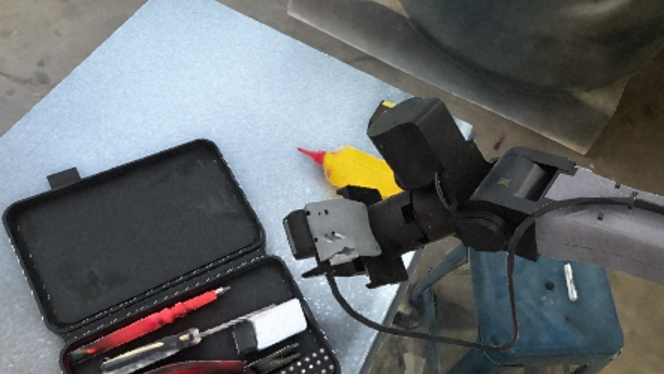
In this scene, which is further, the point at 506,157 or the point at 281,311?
the point at 281,311

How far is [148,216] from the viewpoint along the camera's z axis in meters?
0.685

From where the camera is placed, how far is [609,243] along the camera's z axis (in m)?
0.349

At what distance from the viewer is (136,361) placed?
0.583 metres

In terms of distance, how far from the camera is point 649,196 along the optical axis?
1.140 ft

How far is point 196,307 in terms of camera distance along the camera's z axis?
625 millimetres

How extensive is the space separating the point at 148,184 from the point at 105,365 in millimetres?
223

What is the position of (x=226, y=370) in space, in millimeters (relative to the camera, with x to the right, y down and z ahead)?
(-109, 194, 584)

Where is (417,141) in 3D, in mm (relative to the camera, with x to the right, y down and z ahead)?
(70, -37, 429)

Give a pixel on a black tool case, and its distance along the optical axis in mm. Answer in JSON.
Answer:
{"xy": [91, 241], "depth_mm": 665}

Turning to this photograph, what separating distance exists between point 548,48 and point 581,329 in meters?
0.804

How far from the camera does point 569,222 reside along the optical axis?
35.9cm

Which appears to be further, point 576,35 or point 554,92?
point 554,92

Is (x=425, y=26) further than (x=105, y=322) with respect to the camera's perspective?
Yes

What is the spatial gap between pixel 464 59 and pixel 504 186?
123.9 cm

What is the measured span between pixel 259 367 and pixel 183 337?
86mm

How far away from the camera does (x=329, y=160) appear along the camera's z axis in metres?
0.733

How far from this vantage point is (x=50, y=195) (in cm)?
68.6
